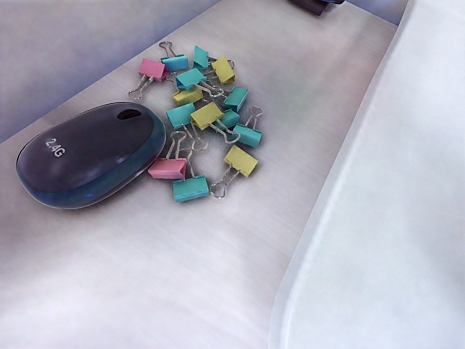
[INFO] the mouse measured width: 57 mm
